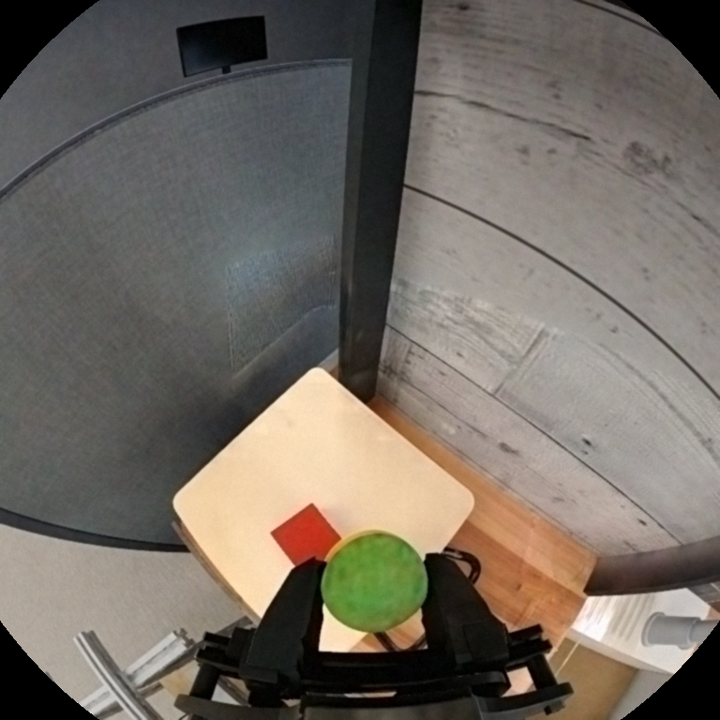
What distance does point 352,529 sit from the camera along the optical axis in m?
0.17

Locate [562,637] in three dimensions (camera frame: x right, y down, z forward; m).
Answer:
(0.207, 0.284, 0.171)

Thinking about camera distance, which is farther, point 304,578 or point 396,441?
point 396,441

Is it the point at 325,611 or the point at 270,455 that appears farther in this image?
the point at 270,455

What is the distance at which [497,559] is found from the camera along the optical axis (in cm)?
23.0

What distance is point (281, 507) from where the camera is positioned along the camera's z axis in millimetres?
172

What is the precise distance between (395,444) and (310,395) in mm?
69

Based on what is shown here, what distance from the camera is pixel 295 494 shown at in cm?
17.7

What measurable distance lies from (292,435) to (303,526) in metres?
0.07

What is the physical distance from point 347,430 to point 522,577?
0.24m

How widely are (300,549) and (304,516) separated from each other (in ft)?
0.06

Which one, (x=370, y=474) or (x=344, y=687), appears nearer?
(x=344, y=687)

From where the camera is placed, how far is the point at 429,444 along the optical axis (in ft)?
0.98

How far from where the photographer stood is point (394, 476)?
0.18 m

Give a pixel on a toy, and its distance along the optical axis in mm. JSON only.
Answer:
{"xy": [370, 600], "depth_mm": 66}

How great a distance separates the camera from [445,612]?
0.205 ft

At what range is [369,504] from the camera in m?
0.17

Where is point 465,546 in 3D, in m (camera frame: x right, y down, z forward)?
(0.099, 0.175, 0.240)
